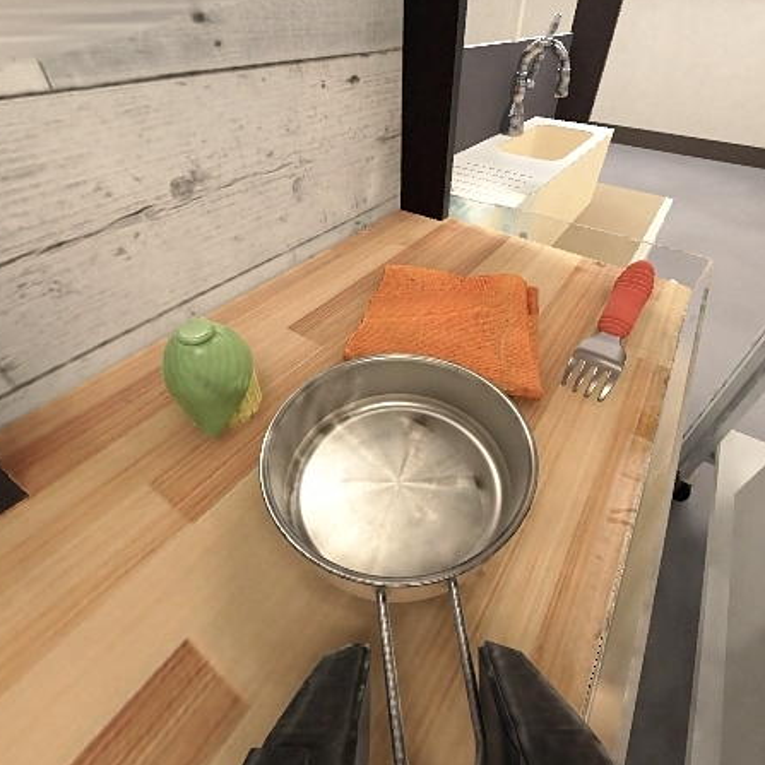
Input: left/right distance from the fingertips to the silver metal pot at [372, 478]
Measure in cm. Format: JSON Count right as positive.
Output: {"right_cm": -1.9}
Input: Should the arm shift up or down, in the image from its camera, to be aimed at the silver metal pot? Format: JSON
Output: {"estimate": "up"}
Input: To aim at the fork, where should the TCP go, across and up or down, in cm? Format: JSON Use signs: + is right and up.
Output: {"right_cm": 10.1, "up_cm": 9.7}
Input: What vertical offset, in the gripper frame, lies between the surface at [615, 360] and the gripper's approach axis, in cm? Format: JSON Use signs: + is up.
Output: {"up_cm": 9.5}
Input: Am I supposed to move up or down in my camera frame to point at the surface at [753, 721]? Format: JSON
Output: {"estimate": "down"}
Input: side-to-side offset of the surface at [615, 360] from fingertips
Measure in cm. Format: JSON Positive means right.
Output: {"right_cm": 10.1}
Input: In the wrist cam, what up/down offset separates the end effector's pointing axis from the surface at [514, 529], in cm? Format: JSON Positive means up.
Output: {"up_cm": 3.3}
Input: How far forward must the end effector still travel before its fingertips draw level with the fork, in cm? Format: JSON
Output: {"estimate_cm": 9.5}
